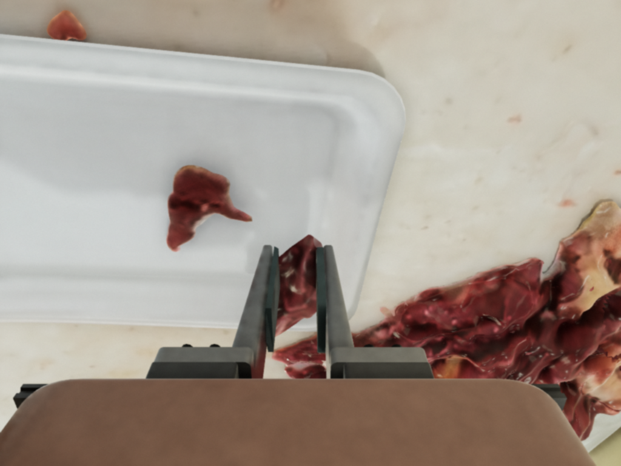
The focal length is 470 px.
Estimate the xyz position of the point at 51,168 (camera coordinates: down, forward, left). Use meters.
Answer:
(-0.028, 0.201, 0.112)

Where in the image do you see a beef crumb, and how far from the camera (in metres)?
(57, 30), 0.165 metres

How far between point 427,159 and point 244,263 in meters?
0.107

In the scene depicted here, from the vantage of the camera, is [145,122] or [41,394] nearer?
[41,394]

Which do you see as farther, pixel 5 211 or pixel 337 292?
pixel 5 211

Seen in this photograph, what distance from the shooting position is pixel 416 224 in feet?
0.793

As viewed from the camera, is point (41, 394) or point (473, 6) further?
point (473, 6)

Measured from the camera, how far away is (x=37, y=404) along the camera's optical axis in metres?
0.111

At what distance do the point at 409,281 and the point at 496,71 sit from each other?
12.4 cm

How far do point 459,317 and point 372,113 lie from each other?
14.7 centimetres

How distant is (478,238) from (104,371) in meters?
0.244

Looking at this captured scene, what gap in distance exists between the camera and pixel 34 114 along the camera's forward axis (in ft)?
0.605

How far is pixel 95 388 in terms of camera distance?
114 millimetres

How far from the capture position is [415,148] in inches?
8.34

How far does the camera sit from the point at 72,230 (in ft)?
0.737

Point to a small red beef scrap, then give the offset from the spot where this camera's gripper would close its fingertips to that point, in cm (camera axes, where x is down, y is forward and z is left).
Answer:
[190, 192], offset (-3.3, -0.3, 4.7)

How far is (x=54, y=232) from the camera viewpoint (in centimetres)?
22.4

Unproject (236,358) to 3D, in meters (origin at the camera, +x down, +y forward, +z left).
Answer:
(0.034, 0.128, 0.020)

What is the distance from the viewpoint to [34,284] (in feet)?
0.786
